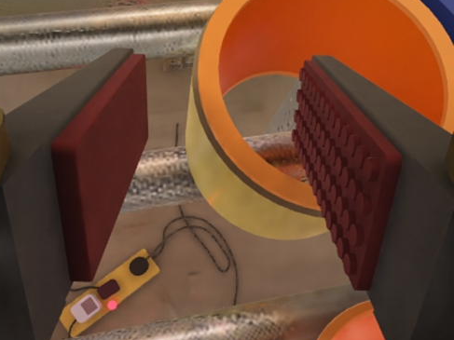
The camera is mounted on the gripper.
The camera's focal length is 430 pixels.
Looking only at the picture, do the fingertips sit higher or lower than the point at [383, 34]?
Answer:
lower
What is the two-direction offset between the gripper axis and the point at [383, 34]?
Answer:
right by 5.4 centimeters, up by 0.8 centimeters
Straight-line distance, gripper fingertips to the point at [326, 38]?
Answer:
7.5 centimeters
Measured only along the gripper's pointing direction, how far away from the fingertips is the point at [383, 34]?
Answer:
4.8 centimeters
